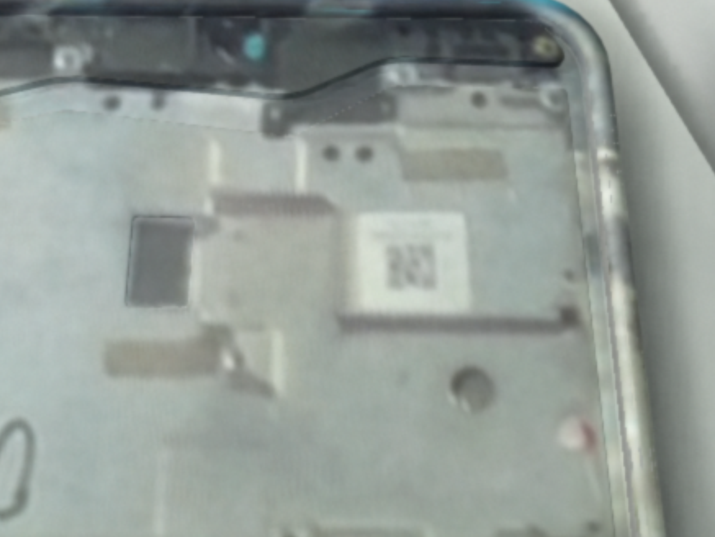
1. How far away from the viewer does pixel <238, 297> sit?
around 12.8 centimeters
2. Between pixel <161, 87> and pixel <362, 347>, what's the distance?
around 3.3 centimeters
3. Need depth of pixel <278, 244> from the camera.
around 13.0 centimeters
4. Does the gap between the lens and pixel <36, 257> exceed 28 centimeters?
no
5. I'd like the distance from the camera to pixel <161, 87>.
around 13.5 centimeters
